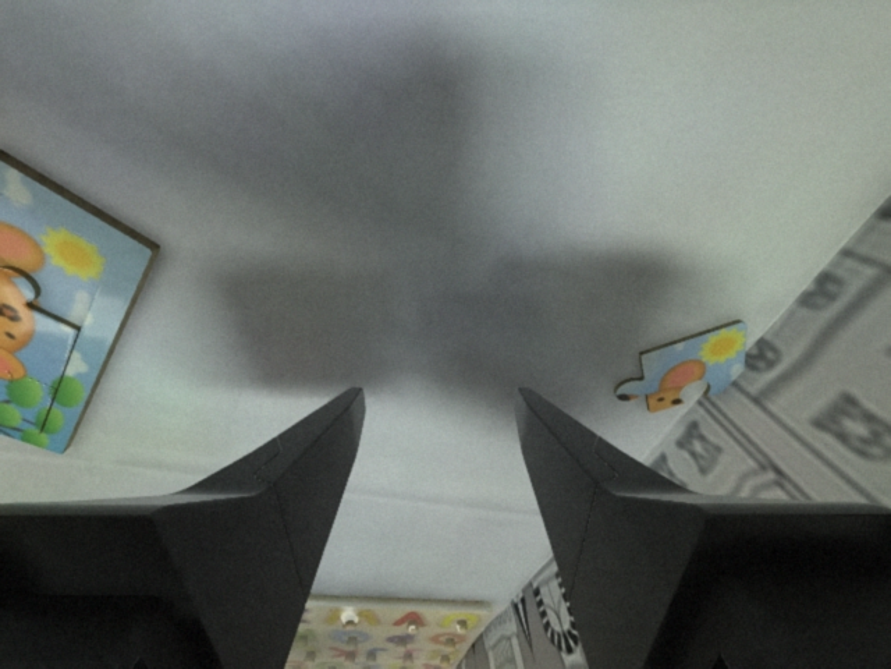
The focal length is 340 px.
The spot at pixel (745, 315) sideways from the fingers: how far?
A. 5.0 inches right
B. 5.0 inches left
A
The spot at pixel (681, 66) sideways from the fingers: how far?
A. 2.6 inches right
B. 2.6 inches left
A
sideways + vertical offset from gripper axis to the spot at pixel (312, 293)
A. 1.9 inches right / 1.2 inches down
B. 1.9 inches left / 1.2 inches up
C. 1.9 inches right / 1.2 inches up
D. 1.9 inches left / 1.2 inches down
B
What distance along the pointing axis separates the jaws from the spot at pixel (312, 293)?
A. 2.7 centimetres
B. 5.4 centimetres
A
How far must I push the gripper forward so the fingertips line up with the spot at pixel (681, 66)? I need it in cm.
1.6 centimetres
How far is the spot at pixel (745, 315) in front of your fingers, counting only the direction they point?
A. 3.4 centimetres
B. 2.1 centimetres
A
